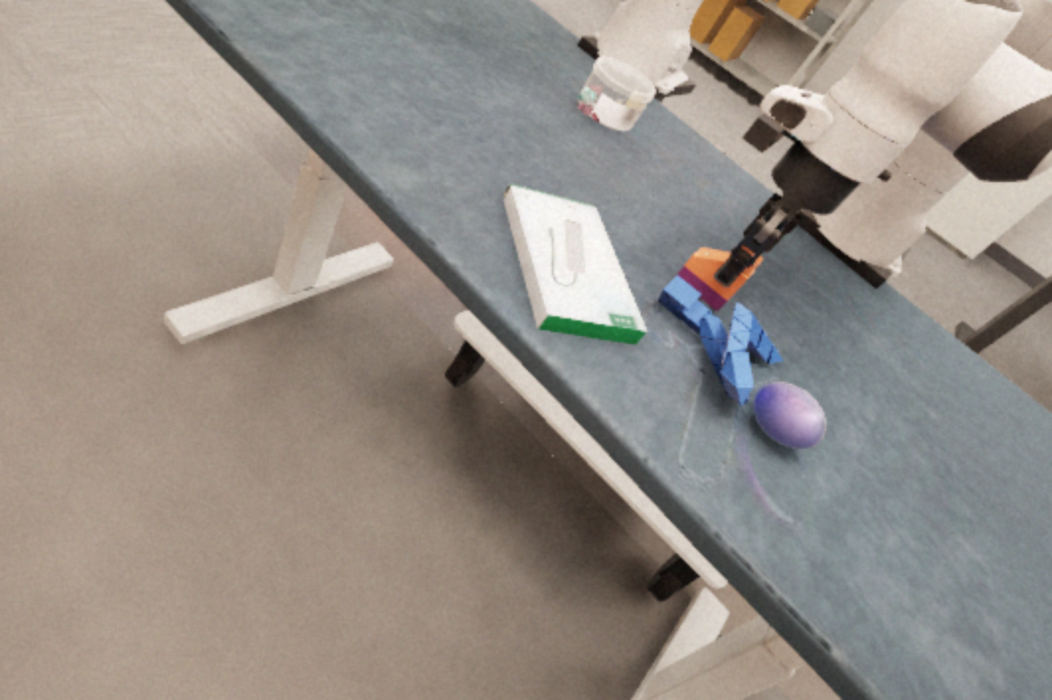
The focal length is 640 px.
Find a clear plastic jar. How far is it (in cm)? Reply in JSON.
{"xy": [608, 101], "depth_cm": 96.1}
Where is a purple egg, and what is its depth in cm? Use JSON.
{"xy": [782, 414], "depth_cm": 59.2}
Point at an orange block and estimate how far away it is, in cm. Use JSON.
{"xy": [712, 258], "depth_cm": 73.0}
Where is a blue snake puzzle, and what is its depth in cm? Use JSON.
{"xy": [730, 358], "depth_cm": 58.4}
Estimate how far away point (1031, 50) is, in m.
0.799
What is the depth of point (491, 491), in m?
1.332
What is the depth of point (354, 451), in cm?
126.4
